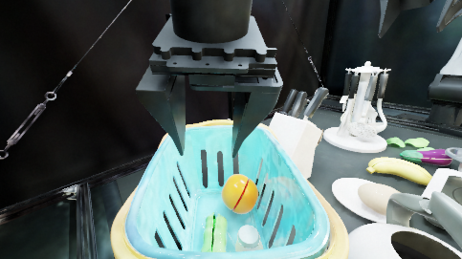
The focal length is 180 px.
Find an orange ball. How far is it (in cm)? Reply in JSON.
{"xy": [234, 182], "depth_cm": 29.1}
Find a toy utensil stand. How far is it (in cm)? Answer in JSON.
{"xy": [372, 143], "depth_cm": 46.0}
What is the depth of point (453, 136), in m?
0.50
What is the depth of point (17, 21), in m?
0.29
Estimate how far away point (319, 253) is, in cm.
12.7
